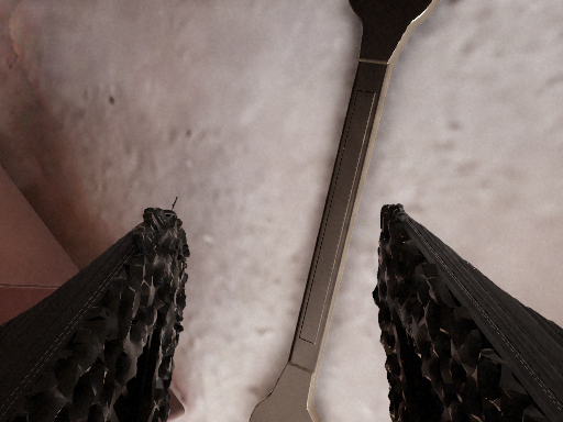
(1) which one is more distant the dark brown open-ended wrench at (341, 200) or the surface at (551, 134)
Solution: the dark brown open-ended wrench at (341, 200)
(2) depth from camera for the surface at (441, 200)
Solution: ~0.160 m
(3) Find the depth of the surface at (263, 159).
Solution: ~0.188 m
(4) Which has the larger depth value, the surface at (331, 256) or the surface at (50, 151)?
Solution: the surface at (50, 151)
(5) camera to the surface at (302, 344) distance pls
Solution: ~0.174 m
